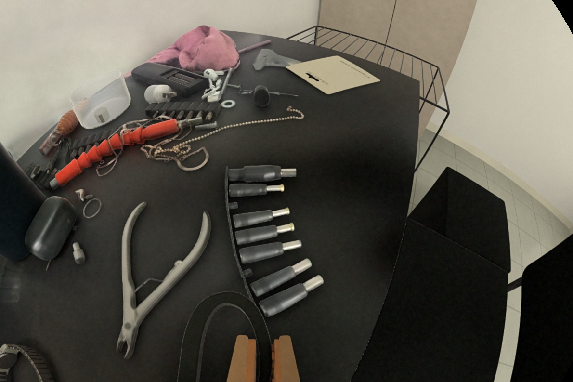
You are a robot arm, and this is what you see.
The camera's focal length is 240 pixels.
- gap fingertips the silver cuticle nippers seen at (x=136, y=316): 9.0 cm
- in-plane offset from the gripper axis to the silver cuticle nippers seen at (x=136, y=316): 8.0 cm left, then 2.4 cm down
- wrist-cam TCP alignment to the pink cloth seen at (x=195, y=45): 11.0 cm left, then 21.7 cm up
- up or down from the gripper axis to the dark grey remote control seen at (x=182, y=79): up
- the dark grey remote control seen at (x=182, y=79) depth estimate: 28.6 cm
